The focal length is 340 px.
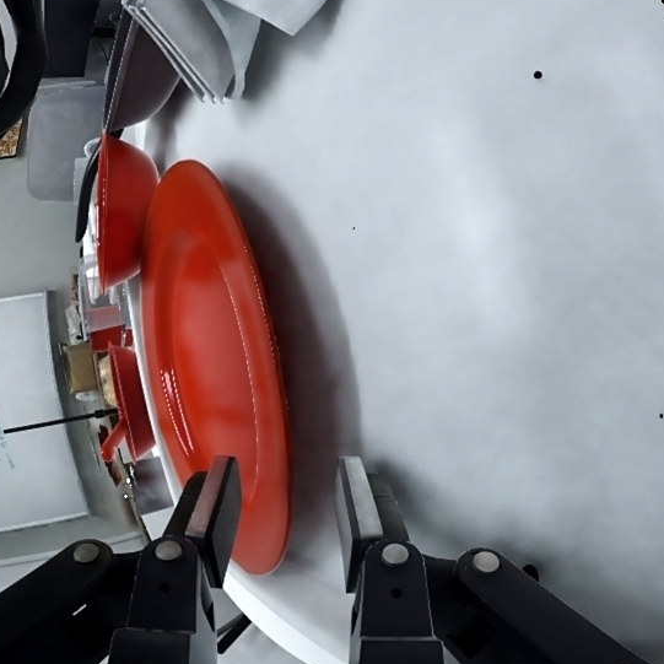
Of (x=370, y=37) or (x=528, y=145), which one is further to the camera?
(x=370, y=37)

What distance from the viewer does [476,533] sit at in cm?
7.7

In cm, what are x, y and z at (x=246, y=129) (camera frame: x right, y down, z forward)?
(-3.9, -9.8, 14.3)

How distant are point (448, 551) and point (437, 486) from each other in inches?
0.89

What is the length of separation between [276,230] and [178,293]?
140 mm

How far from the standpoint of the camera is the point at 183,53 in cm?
9.7

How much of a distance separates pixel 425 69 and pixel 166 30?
3.84 inches

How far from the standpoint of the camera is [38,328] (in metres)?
1.274

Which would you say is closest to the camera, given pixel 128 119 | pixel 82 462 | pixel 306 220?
pixel 306 220

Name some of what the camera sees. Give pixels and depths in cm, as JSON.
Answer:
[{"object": "red bowl", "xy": [128, 194], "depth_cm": 22.4}, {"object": "red plate", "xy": [199, 250], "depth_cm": 19.2}]

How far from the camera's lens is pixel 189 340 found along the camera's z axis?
0.228 meters

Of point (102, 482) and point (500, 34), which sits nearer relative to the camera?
point (500, 34)

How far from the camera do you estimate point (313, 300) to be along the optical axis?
12.1 centimetres

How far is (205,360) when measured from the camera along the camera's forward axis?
0.674ft

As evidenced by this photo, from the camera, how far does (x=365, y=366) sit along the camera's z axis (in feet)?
0.344

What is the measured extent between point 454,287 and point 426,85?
54 millimetres

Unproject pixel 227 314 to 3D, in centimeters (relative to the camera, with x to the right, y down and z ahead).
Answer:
(-5.3, -0.9, 16.9)

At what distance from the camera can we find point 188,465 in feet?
0.809
